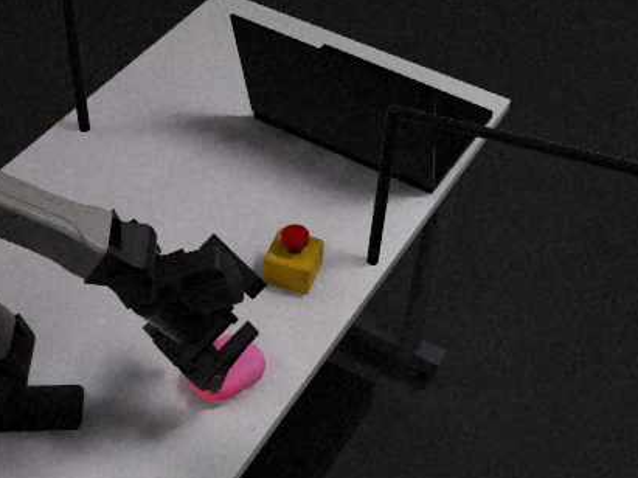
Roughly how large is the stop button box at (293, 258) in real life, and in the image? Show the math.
Actual size ≈ 9.4 cm
Edges: (280, 286), (308, 230)
Size in pixels = √((308 − 280)² + (286 − 230)²) = 63 px
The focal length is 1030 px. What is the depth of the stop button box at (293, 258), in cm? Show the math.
Distance from the camera = focal length × actual size ÷ size in pixels = 1030 × 9.4 ÷ 63 = 153.7 cm
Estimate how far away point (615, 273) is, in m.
2.634
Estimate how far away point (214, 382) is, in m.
1.296
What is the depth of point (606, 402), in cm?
235.9
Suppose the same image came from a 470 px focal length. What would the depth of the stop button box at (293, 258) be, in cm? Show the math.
Distance from the camera = focal length × actual size ÷ size in pixels = 470 × 9.4 ÷ 63 = 70.1 cm
